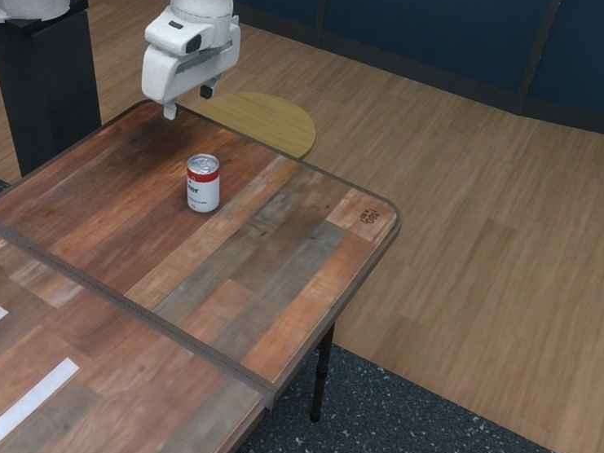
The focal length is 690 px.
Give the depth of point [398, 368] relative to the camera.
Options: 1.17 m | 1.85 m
1.85 m
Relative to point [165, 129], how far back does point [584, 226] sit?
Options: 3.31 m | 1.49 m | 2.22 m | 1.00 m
1.00 m
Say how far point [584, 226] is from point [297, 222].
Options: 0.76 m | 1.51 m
1.51 m
